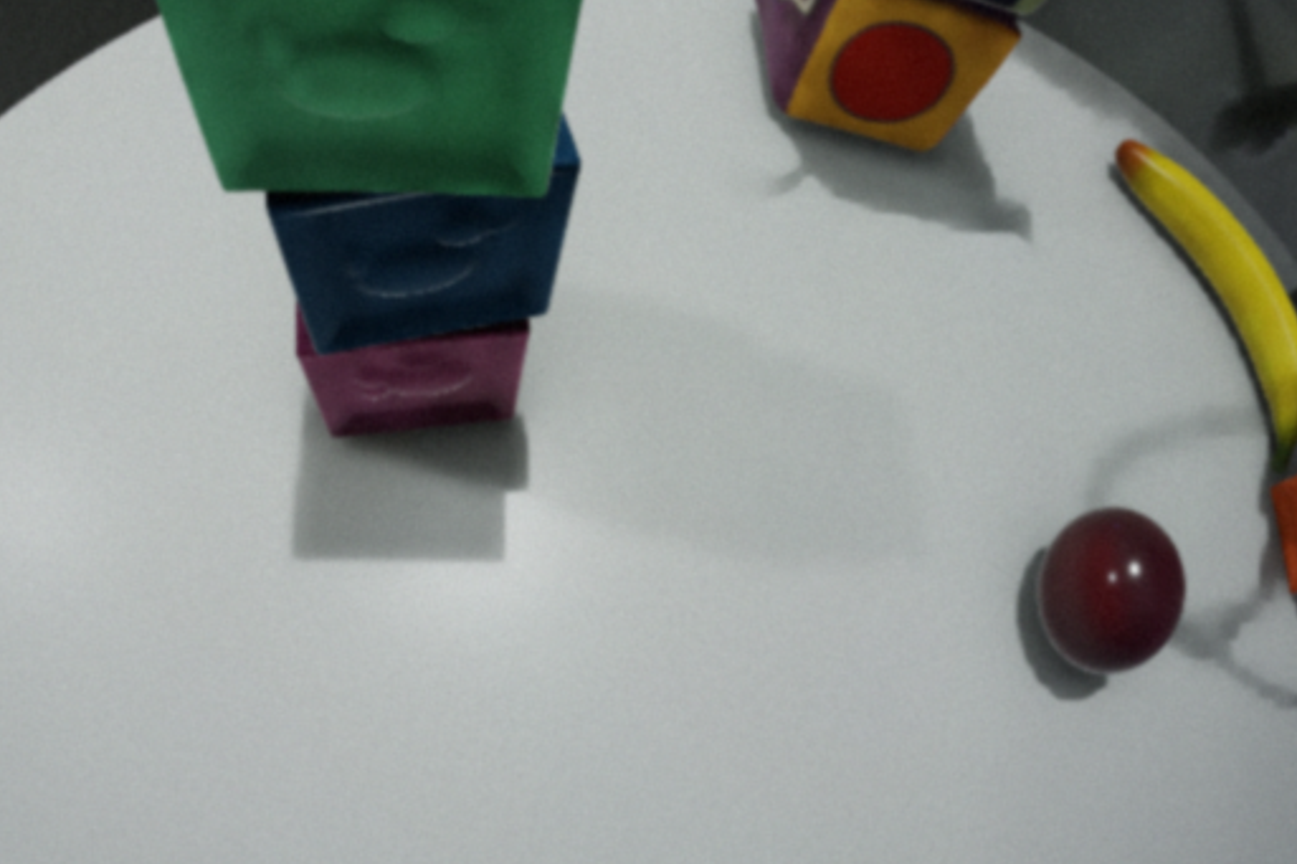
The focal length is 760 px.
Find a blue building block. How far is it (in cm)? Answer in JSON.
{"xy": [487, 264], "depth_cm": 15.3}
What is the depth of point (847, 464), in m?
0.230
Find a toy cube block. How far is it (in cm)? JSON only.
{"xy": [860, 36], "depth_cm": 23.3}
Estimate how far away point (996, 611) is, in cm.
21.9
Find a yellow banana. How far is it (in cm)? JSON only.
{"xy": [1217, 231], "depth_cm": 27.5}
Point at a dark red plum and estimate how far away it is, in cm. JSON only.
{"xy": [1126, 609], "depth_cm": 17.8}
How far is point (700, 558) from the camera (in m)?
0.213
